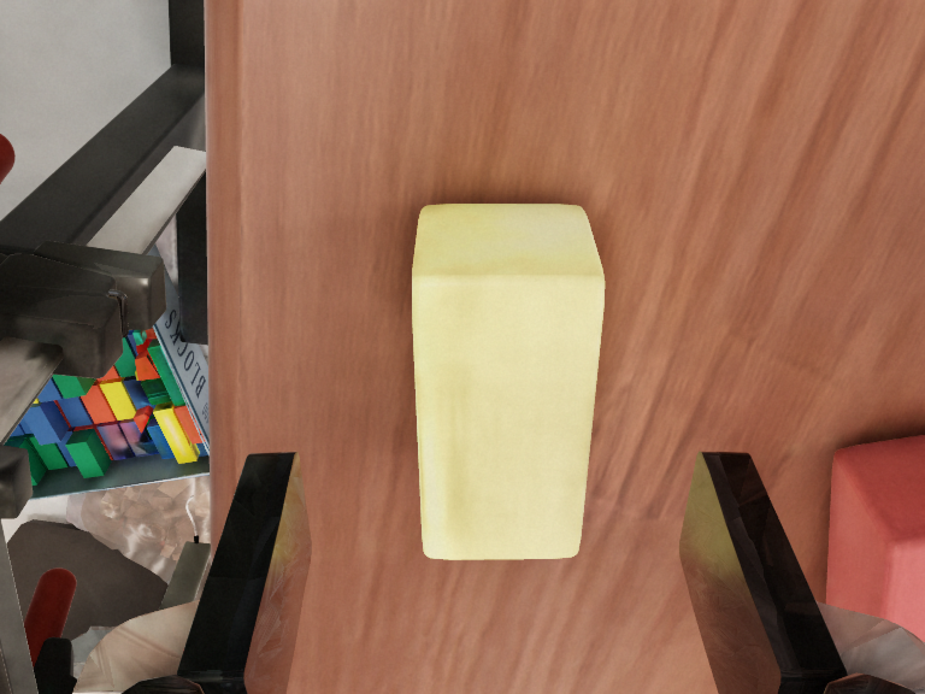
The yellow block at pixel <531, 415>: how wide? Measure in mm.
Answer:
29 mm
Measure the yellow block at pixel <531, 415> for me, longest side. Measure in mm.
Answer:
64 mm
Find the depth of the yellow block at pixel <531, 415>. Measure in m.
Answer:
0.135 m
